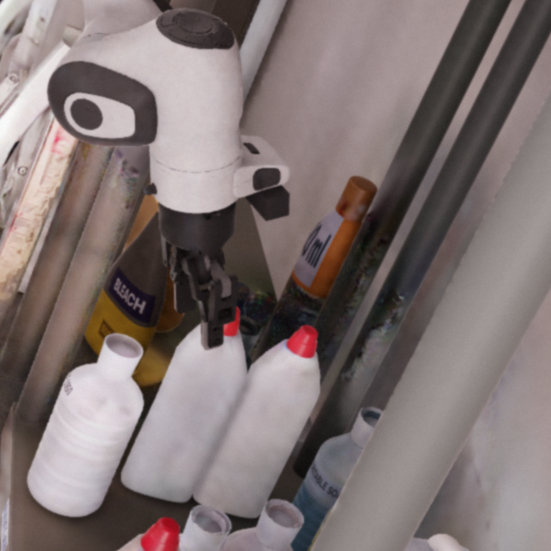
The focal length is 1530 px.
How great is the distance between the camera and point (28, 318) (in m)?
1.857

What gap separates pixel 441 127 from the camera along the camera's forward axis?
181.2cm

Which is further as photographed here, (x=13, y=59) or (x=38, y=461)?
(x=13, y=59)

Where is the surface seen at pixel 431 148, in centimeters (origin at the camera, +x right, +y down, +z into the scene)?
(18.6, -15.2, 182.6)

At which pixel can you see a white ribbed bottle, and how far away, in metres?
[66,447], 1.678 metres

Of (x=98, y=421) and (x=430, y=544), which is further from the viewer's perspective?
(x=98, y=421)

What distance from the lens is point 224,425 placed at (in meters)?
1.776

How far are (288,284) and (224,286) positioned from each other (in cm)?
54.4

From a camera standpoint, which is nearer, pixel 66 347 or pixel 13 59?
pixel 66 347

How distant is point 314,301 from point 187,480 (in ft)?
1.044

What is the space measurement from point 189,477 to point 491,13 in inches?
25.22

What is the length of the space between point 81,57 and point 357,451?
0.590 metres

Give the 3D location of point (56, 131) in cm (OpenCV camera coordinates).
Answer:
(-24.3, -16.0, 170.3)

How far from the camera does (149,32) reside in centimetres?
136.8

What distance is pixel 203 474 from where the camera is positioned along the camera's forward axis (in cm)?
182.0

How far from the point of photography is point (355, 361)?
1.873m

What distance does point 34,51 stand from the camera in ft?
6.411

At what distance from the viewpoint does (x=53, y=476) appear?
5.577ft
